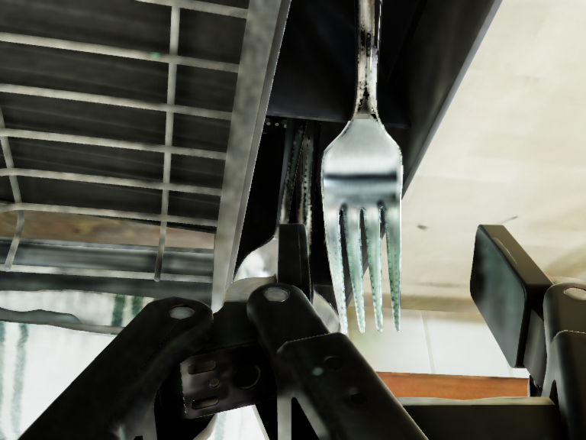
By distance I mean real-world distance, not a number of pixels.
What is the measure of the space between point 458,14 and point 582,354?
0.343ft

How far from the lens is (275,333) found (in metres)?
0.11

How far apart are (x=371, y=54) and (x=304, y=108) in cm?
2.6

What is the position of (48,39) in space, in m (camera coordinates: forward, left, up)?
(0.281, 0.109, 0.081)

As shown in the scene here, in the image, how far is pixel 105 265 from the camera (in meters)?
0.38

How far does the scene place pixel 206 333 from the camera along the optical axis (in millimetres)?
116

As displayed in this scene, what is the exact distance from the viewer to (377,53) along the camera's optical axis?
7.35 inches

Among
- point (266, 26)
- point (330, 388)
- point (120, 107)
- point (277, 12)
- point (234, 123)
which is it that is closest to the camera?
point (330, 388)

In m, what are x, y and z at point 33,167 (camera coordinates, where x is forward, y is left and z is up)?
(0.367, 0.151, 0.031)

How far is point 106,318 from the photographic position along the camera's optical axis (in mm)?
357

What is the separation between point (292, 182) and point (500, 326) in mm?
119

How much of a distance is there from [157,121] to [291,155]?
116 mm

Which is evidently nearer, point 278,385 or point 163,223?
point 278,385

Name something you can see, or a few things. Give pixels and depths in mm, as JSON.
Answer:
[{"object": "silver fork", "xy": [360, 173], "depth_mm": 203}, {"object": "dish rack", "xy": [46, 266], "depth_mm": 376}]

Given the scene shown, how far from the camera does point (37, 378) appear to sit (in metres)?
0.35

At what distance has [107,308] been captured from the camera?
358 mm

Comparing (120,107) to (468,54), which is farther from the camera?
(120,107)

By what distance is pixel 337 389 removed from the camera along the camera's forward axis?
90 millimetres
